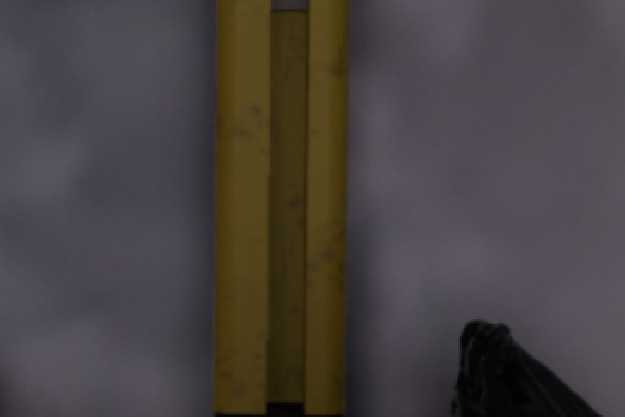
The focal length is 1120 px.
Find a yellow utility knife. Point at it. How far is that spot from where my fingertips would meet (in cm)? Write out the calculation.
Where the fingertips would meet: at (211, 375), depth ≈ 10.9 cm
Yellow utility knife: at (296, 225), depth ≈ 11.8 cm
Ahead = object depth - fingertip depth = 11.8 - 10.9 = 0.9 cm
Right of the fingertips ≈ 0.9 cm
Down from the fingertips ≈ -1.5 cm
Straight-line distance = sqrt(ahead^2 + right^2 + down^2) = sqrt(0.9^2 + 0.9^2 + (-1.5)^2) = 2.0 cm
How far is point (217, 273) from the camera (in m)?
0.116
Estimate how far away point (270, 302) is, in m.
0.118
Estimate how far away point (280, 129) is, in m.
0.118
